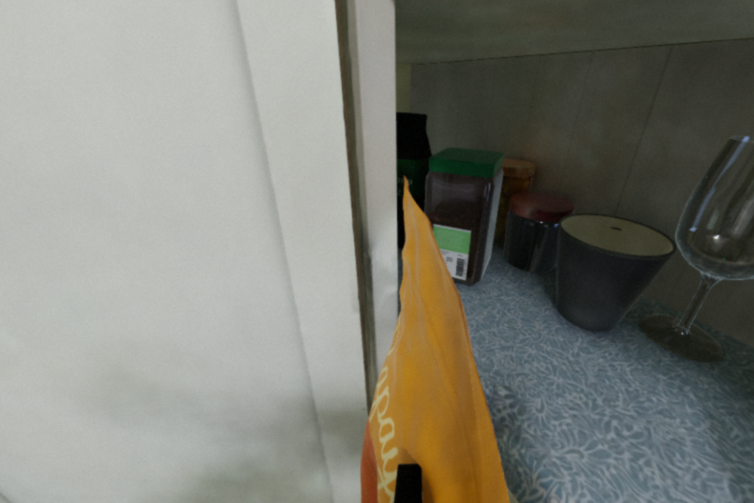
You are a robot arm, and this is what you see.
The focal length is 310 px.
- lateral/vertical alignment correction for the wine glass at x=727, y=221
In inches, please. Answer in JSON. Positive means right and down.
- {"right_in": 9.2, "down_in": -2.0}
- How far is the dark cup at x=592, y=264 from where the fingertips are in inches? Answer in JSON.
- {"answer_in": 9.5}
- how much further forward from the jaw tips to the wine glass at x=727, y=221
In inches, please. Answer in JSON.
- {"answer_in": 6.3}
